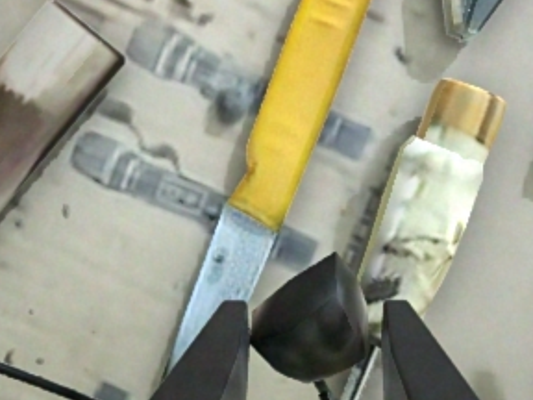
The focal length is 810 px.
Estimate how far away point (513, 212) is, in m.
0.29
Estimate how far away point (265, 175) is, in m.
0.28
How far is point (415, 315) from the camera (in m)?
0.13
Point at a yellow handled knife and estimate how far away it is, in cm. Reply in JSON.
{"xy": [300, 60], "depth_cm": 28.1}
